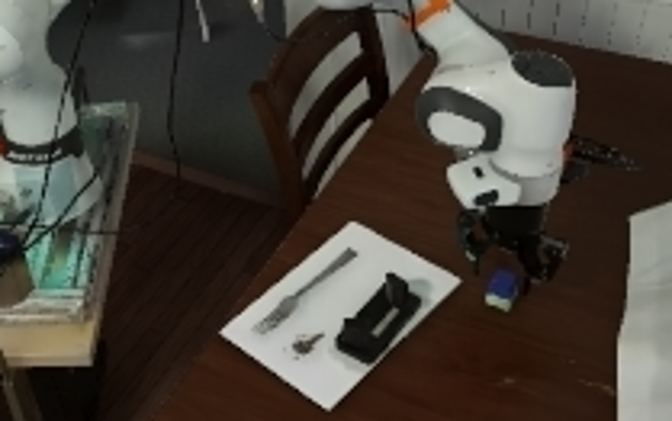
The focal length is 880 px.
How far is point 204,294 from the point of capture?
2325 millimetres

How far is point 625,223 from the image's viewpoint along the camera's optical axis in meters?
1.408

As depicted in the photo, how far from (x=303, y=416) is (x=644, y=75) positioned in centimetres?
97.0

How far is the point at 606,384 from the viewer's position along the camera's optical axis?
118.5 centimetres

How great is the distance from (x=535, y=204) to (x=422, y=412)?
0.298 m

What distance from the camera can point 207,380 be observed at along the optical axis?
1180 millimetres

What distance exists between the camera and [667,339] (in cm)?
110.4

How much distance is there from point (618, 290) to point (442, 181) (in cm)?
32.6

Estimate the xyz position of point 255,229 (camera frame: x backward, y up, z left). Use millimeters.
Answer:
(-2510, -54, 235)

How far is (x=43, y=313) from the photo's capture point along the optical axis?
3.953 ft

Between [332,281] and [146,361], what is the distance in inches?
39.63

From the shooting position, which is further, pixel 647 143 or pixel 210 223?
pixel 210 223

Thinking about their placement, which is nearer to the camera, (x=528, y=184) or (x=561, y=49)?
(x=528, y=184)

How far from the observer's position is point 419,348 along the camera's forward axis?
122.5 cm

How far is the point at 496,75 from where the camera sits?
1044 millimetres

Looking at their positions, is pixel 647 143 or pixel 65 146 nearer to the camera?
pixel 65 146

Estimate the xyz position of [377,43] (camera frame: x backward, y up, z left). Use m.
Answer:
(-1.696, 0.321, -0.075)
